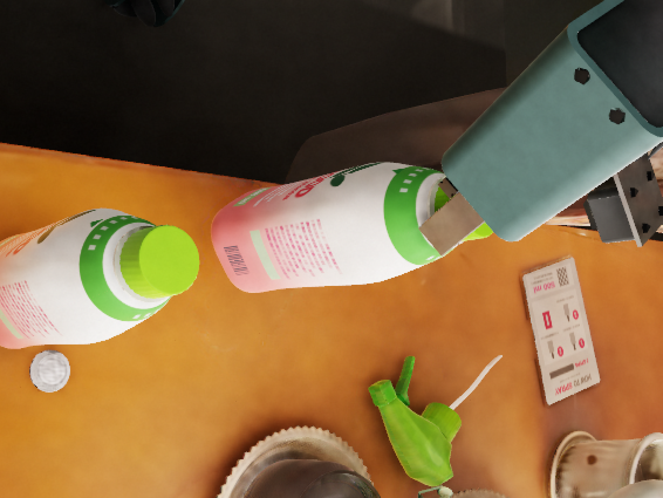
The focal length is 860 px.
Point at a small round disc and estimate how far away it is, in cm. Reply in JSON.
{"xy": [39, 356], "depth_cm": 52.2}
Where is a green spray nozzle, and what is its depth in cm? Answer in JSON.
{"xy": [411, 448], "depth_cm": 67.5}
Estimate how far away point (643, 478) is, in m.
0.832
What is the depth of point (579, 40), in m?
0.263
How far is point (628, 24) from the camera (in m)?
0.278
